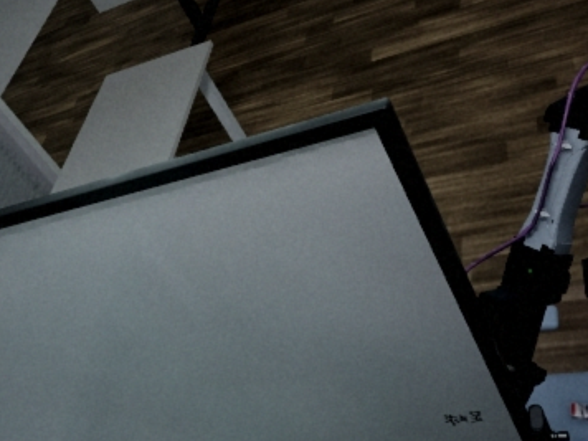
Pixel x=268, y=286 — depth? Tell me briefly.
=> Roughly 93.6 centimeters.
How far is the whiteboard at x=185, y=334 from where the picture was taken? Answer in a sentence.
=> Its depth is about 103.4 centimeters.
Which is the more distant of pixel x=422, y=372 and pixel x=352, y=192? Answer in a sentence.
=> Pixel x=422, y=372 is deeper.
Given pixel x=121, y=210 and pixel x=364, y=428, return the one farther from the camera. Answer in a sentence.
=> Pixel x=364, y=428 is the farther one.
Next, the distance between pixel x=422, y=372 and the whiteboard at x=185, y=334. Tell me briefly.
=> Somewhere around 31.5 centimeters.
What's the straight distance from pixel x=493, y=316 over to pixel x=78, y=362? Tell me briefly.
=> ~61.1 centimeters
